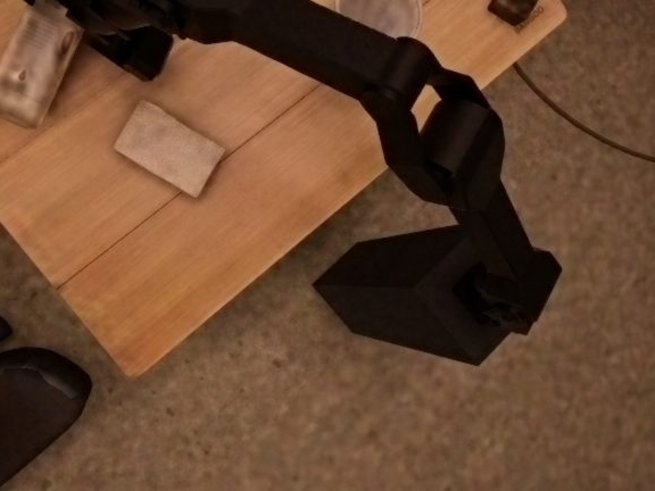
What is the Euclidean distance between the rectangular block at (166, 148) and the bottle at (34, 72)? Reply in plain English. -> Approximately 16.1 centimeters.
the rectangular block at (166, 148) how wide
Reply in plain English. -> Close to 7.0 centimeters.
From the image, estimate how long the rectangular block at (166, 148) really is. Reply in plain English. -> 11.4 centimeters end to end.
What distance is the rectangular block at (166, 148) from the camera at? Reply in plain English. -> The camera is 63.2 centimeters from the rectangular block at (166, 148).
